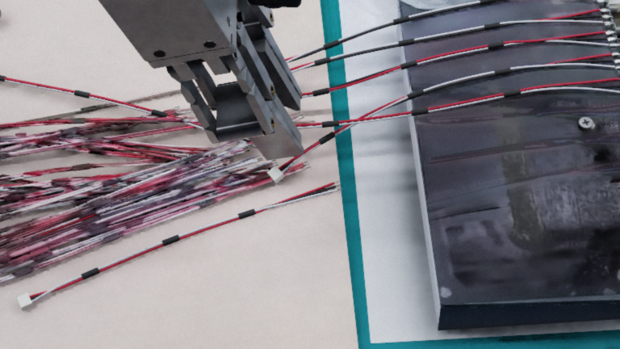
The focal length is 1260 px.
The scene depth at the potentiometer @ column 614, row 47 is 70.5 centimeters.
Measured from the camera, the loose wire harness @ column 136, row 205 is 67.0 centimeters away.
The white sheet @ column 384, row 174 has a depth from the camera of 69.1 centimeters.
